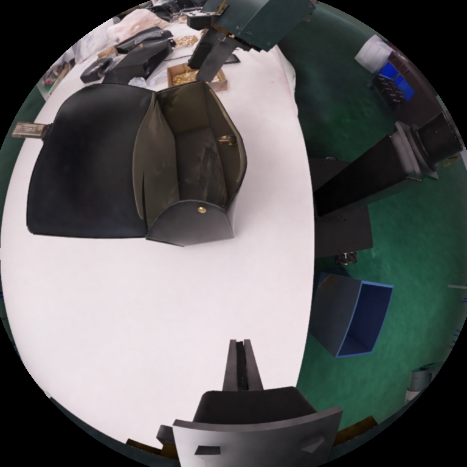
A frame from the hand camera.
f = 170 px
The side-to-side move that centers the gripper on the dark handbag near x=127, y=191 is 11 cm left.
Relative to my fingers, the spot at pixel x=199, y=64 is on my left.
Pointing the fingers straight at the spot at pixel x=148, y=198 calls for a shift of 10 cm left and 12 cm up.
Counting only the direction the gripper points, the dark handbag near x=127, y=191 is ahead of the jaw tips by 6 cm.
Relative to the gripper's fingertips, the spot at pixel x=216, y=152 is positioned 4 cm left, 23 cm up and 21 cm forward.
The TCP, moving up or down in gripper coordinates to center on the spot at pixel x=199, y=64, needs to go 33 cm up.
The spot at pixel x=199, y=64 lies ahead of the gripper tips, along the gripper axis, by 7 cm.
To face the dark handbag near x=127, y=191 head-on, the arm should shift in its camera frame up.
